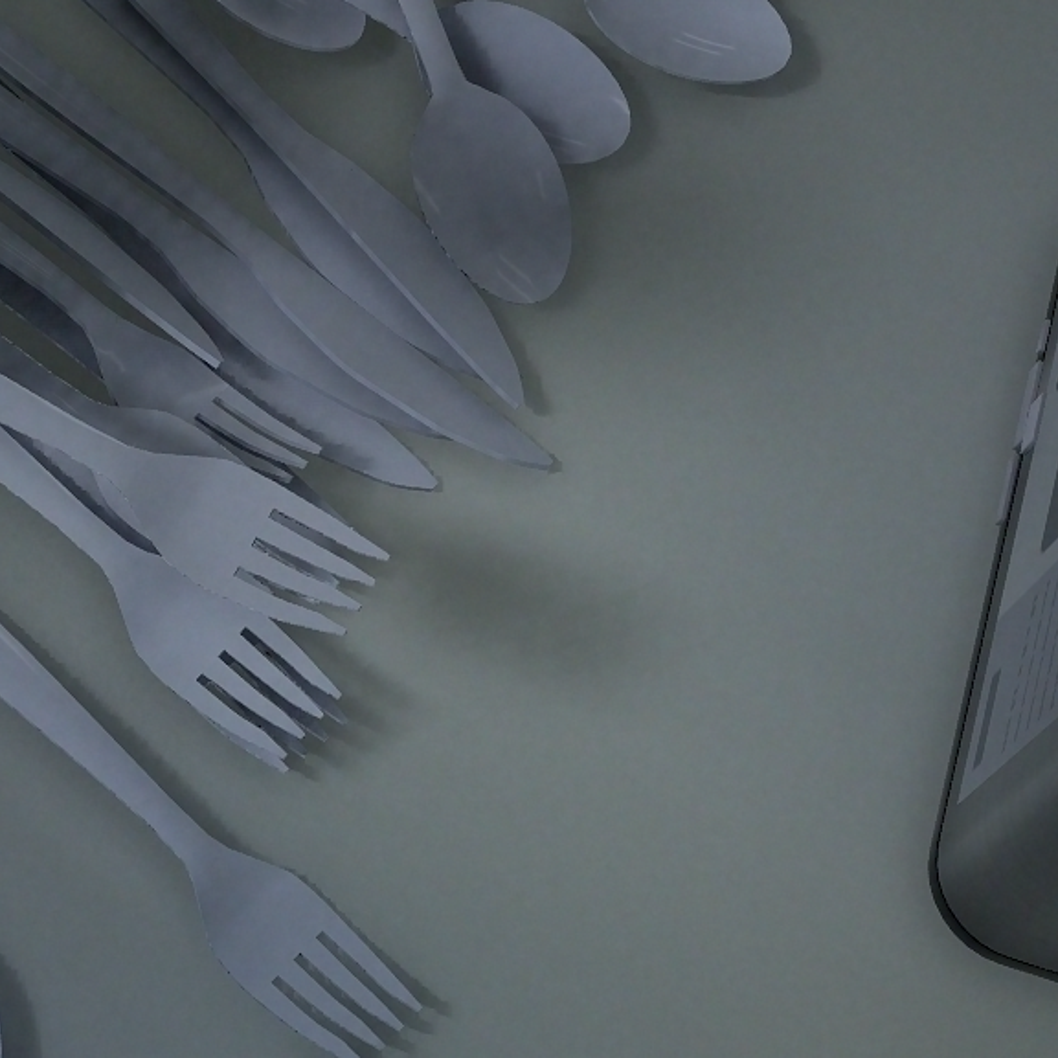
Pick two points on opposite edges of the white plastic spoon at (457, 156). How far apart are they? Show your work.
Real size ≈ 2.9 cm
Edge pixels: (411, 179), (530, 120)
Size in the image = √((530 − 411)² + (179 − 120)²) = 133 px
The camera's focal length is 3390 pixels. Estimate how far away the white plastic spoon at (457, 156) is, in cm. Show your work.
Distance = focal length × real size ÷ size in the image = 3390 × 2.9 ÷ 133 = 73.9 cm
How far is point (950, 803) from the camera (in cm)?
69.3
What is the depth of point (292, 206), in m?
0.723
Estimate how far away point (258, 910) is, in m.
0.667
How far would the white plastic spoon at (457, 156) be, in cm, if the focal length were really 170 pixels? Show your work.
Distance = focal length × real size ÷ size in the image = 170 × 2.9 ÷ 133 = 3.7 cm
